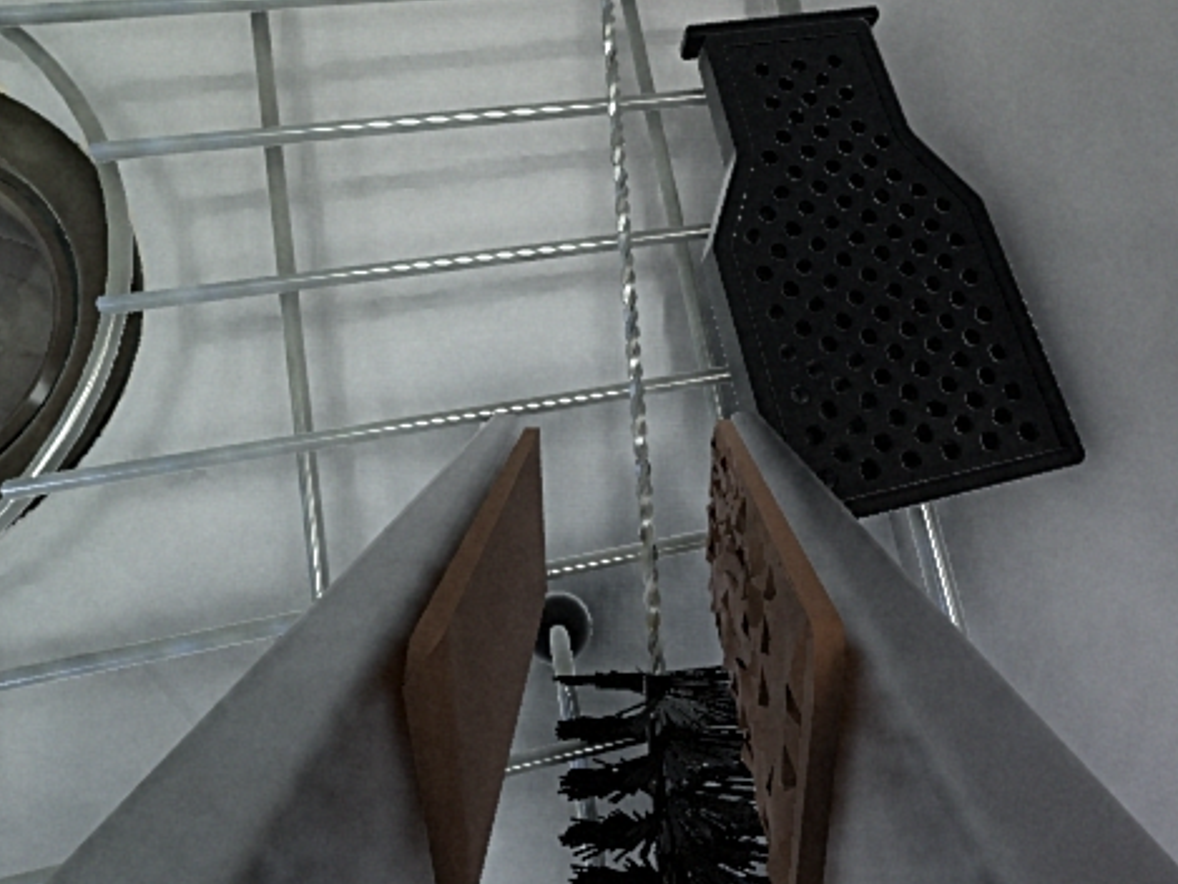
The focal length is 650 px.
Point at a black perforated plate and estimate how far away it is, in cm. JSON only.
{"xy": [865, 302], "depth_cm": 10.9}
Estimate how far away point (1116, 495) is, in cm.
10.4
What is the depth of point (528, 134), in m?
0.143
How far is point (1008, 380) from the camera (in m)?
0.109
